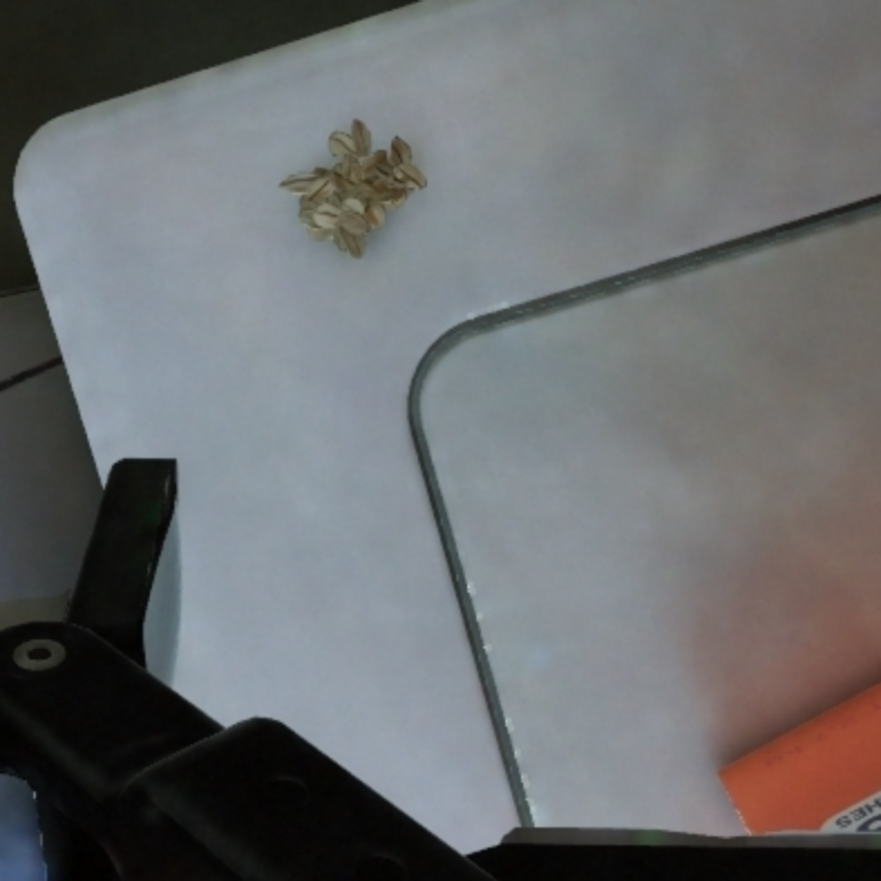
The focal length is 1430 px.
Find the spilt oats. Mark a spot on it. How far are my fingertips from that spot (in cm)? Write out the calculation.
Where the fingertips would meet: at (542, 489), depth ≈ 17.0 cm
Spilt oats: at (363, 195), depth ≈ 37.7 cm
Forward = object depth - fingertip depth = 37.7 - 17.0 = 20.7 cm
Right of the fingertips ≈ -0.9 cm
Down from the fingertips ≈ -7.1 cm
Total distance = √(forward² + right² + down²) = √(20.7² + (-0.9)² + (-7.1)²) = 21.9 cm
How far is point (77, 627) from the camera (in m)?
0.12
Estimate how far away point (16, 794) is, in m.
0.11
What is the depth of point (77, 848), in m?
0.11
